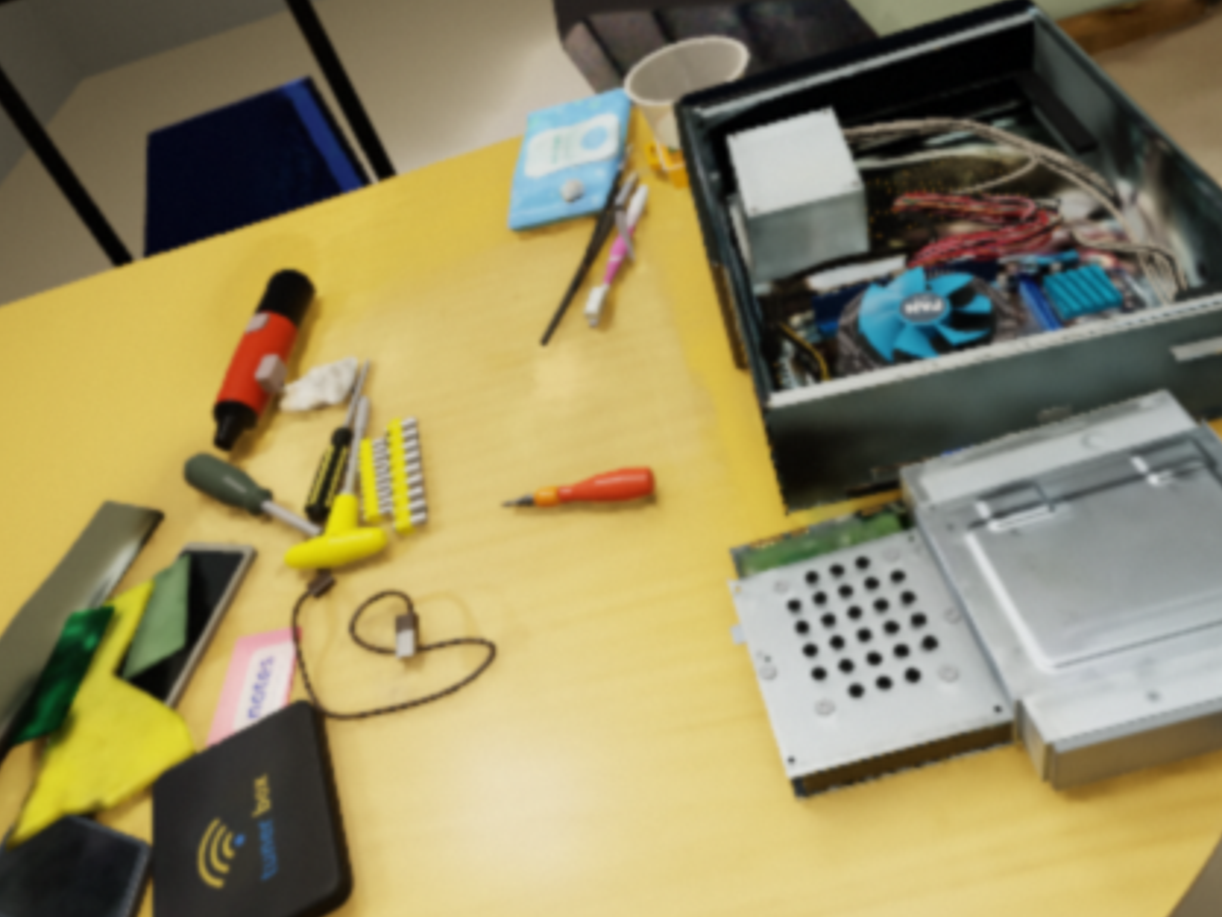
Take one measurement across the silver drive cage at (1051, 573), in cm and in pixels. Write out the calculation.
Actual size ≈ 17.7 cm
Endpoints: (1015, 434), (1104, 778)
Size in pixels = √((1104 - 1015)² + (778 - 434)²) = 355 px
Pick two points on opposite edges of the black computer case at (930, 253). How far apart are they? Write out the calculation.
Actual size ≈ 28.7 cm
Endpoints: (718, 305), (1218, 185)
Size in pixels = √((1218 - 718)² + (305 - 185)²) = 514 px
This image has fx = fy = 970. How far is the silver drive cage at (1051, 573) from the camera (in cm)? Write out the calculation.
Distance = focal length · actual size / size in pixels = 970 · 17.7 / 355 = 48.4 cm
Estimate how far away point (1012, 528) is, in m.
0.49
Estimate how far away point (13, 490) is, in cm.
86.5
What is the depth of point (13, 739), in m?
0.62
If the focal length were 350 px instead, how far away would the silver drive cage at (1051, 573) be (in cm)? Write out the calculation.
Distance = focal length · actual size / size in pixels = 350 · 17.7 / 355 = 17.5 cm
